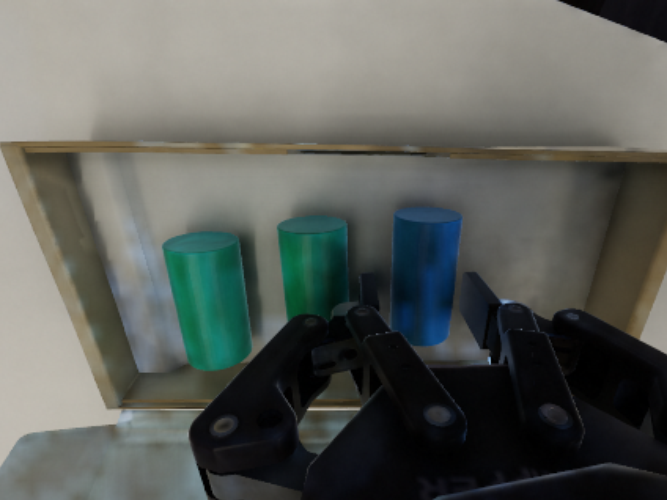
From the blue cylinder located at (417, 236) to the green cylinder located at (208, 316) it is 97 mm.
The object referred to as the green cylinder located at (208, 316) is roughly 66 mm long.
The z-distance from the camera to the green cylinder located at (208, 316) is 151 mm.
